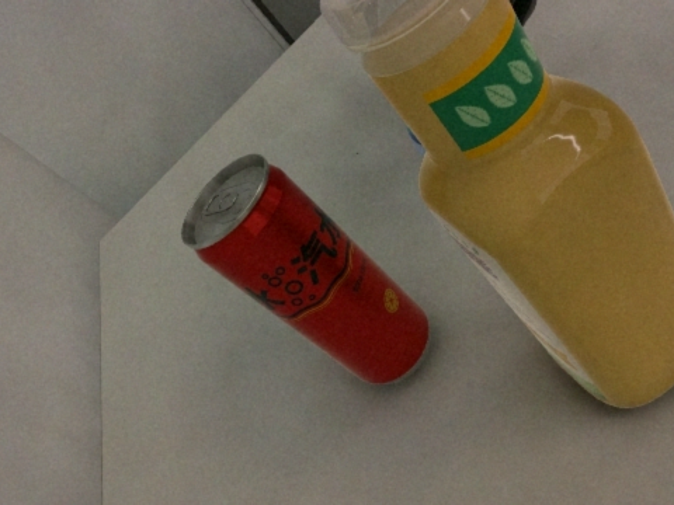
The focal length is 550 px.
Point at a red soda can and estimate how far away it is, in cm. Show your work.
Position in the image: (347, 307)
Edge pixels: (207, 183), (408, 375)
Size in the image = sqrt((408 - 207)**2 + (375 - 183)**2) = 278 px
True size ~ 15.0 cm
Distance = focal length * true size / size in the image = 550 * 15.0 / 278 = 29.7 cm
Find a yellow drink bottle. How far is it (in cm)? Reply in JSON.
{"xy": [629, 309], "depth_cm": 19.2}
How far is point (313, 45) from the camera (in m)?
0.737
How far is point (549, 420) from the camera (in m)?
0.254
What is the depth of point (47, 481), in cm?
41.0
